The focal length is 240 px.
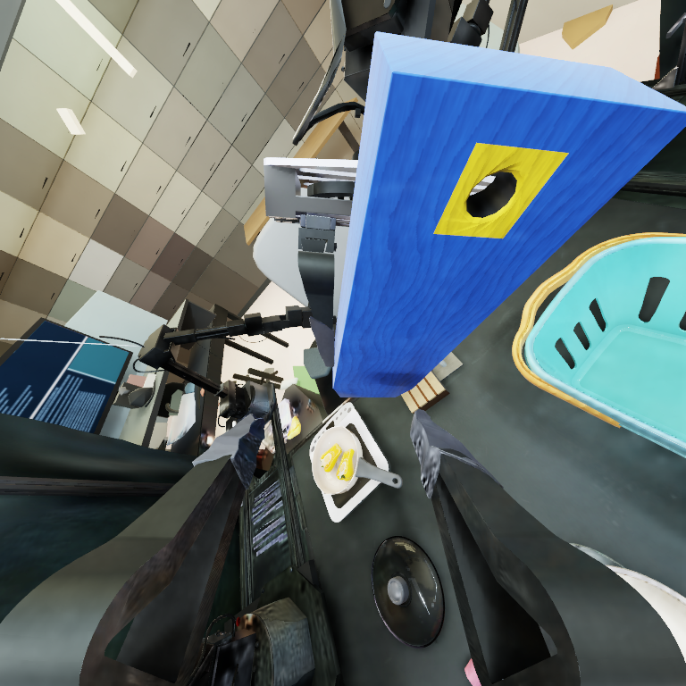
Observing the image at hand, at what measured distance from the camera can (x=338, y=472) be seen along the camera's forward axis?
44.9 centimetres

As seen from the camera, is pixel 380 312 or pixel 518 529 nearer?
pixel 518 529

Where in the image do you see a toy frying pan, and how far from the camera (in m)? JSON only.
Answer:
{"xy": [380, 474], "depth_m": 0.380}

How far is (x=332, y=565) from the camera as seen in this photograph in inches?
17.15

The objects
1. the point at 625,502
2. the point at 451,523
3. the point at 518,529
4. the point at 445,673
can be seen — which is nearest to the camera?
the point at 518,529

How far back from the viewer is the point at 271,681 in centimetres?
31.7

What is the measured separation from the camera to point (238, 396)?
28.41 inches

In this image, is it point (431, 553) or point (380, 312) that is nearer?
point (380, 312)

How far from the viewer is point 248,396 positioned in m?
0.724

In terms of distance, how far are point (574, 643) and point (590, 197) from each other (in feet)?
0.308

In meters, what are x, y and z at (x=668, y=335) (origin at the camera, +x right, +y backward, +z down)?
(0.388, -0.288, -0.009)

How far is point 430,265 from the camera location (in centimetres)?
7.9

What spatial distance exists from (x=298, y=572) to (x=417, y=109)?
0.615 metres

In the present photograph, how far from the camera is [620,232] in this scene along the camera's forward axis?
0.367 meters

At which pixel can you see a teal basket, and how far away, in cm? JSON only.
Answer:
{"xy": [619, 379], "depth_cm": 30.0}

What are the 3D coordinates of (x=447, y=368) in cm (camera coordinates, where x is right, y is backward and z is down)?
(19.4, -45.0, 4.7)

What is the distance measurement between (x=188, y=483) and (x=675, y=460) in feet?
1.439

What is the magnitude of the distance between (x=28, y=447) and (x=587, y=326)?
1007mm

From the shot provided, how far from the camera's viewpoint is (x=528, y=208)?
0.207 feet
